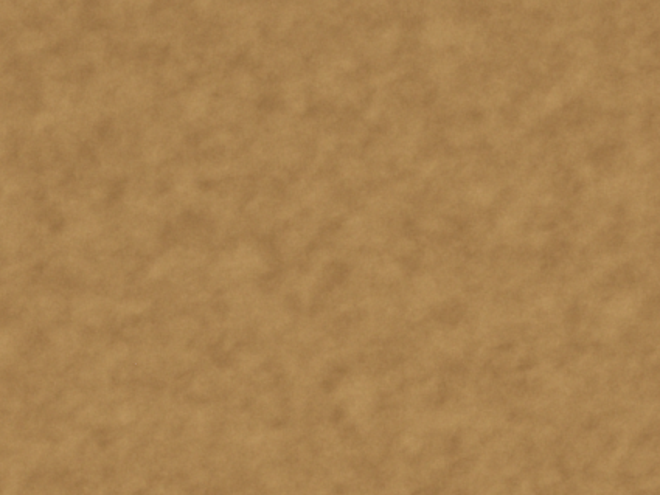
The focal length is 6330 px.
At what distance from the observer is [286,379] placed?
1211 millimetres

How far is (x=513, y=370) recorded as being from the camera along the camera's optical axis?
1.23 metres

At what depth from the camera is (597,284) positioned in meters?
1.23

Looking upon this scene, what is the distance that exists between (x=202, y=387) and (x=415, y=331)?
43mm

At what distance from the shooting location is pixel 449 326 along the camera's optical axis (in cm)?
121.8

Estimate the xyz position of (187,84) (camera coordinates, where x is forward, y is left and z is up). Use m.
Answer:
(1.164, 0.026, 0.030)

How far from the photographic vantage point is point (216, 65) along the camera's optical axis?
1164mm

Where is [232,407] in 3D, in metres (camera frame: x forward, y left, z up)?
(1.210, 0.019, -0.031)

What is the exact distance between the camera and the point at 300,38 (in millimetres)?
1168

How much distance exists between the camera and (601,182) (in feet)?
3.98

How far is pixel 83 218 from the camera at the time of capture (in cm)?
117.3

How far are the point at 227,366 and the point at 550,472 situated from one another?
79 mm

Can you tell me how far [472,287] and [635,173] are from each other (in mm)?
38

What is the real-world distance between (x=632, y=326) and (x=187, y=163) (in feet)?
0.36

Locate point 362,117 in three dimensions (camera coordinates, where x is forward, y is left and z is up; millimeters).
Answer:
(1183, -6, 24)

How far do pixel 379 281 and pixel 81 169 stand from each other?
71mm

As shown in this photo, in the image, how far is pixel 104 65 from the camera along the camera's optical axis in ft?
3.79

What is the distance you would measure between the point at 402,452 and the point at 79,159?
0.346 feet
